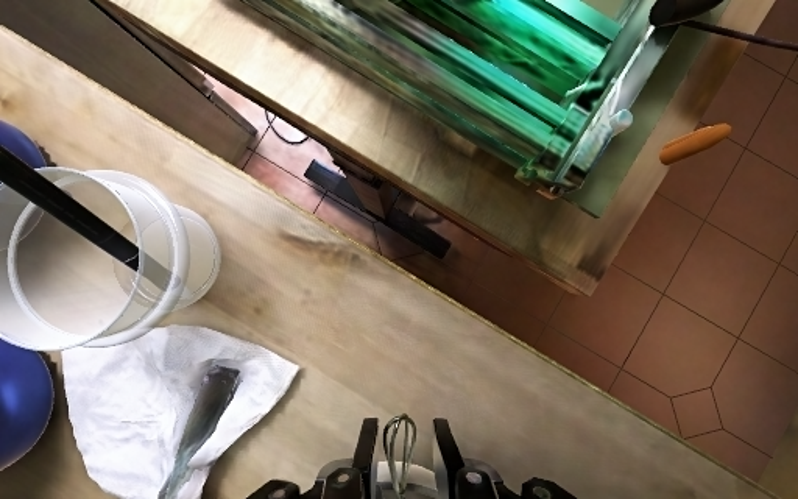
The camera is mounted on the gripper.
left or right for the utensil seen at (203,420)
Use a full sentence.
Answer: The utensil seen at (203,420) is positioned to the gripper's left.
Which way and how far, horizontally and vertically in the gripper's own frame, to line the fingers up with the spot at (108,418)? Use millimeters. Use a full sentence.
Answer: The in-plane displacement from the gripper axis to the spot at (108,418) amounts to 209 mm to the left and 19 mm down.
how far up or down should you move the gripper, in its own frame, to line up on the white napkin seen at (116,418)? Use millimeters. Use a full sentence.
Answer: The up/down offset of the white napkin seen at (116,418) from the tool axis, in the gripper's own frame, is 19 mm down.
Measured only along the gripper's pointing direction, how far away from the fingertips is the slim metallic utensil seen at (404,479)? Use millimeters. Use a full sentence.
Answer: Measured along the approach axis, the fingertips are short of the slim metallic utensil seen at (404,479) by 6 mm.
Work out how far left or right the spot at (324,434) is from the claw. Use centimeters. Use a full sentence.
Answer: The lateral move that lines the hand up with the spot at (324,434) is 5.6 cm to the left.
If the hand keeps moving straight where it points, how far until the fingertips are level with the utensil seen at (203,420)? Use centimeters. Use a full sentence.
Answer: Projected onto the approach axis, the distance from the fingertips to the utensil seen at (203,420) comes to 5.5 cm.
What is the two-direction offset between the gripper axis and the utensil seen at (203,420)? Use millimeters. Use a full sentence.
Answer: The sideways and vertical offset from the gripper's axis to the utensil seen at (203,420) is 136 mm to the left and 16 mm down.
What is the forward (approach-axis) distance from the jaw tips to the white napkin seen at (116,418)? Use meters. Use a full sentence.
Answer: Along the gripper's pointing direction, the white napkin seen at (116,418) lies ahead of the fingertips by 0.063 m.
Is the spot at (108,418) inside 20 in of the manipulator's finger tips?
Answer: yes
